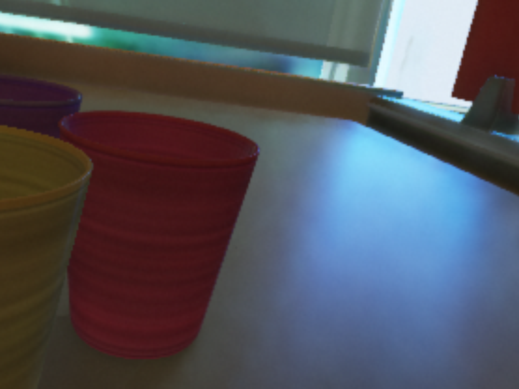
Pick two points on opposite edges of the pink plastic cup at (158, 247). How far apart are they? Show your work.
Real span ~ 10.4 cm
Edges: (158, 114), (158, 357)
Span in pixels = 357 - 114 = 243 px
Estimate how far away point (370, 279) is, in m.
0.302
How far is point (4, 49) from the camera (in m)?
0.851
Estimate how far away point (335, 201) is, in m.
0.447
